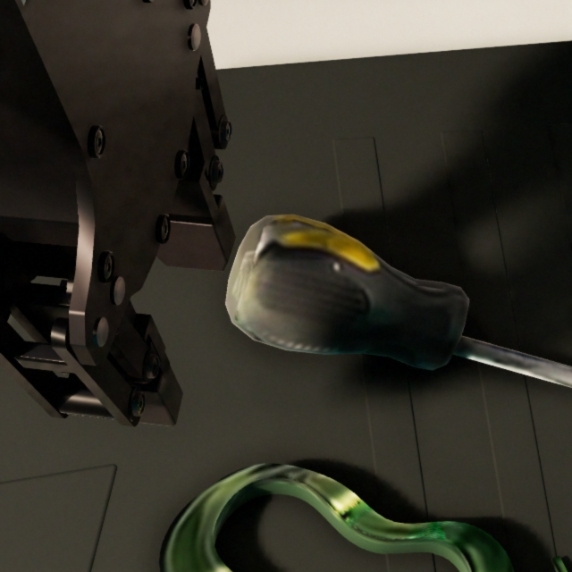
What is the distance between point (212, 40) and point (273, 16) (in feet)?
0.071

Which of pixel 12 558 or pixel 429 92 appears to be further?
pixel 429 92

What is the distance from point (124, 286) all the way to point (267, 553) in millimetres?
125

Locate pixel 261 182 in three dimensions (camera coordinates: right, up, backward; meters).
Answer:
(-0.007, 0.028, -0.483)

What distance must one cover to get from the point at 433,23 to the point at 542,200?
11.3cm

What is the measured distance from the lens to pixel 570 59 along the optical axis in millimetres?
505

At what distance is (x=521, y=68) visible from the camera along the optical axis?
0.503 m

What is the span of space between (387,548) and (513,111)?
0.444 ft

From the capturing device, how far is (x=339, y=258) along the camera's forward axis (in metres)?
0.439

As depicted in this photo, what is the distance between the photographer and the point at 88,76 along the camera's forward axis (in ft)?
1.004

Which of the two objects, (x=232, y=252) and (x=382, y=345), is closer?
(x=382, y=345)

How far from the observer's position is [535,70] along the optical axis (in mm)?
503

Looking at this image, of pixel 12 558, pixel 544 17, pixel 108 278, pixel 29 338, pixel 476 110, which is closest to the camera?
pixel 108 278

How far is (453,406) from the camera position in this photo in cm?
45.3

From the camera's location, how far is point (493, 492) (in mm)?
442

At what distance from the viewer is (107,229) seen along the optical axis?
32.2cm

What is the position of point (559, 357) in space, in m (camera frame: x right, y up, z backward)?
(0.071, -0.018, -0.460)
